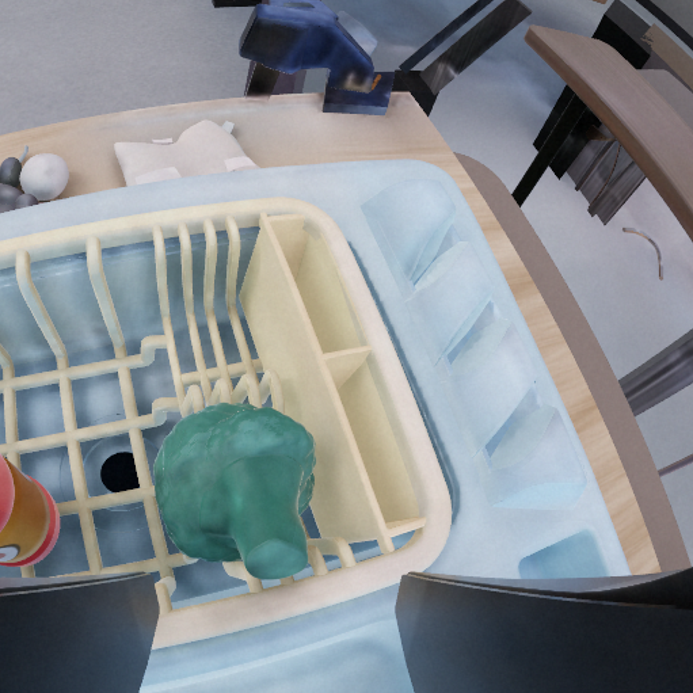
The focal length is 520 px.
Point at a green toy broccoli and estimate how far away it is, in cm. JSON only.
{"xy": [219, 507], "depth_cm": 12.7}
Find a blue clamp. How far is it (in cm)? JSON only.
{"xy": [292, 23], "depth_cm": 28.6}
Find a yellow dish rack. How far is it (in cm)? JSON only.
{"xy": [319, 379], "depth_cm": 15.2}
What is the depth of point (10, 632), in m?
0.04
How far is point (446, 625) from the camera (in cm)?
6.6
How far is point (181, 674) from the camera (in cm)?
11.4
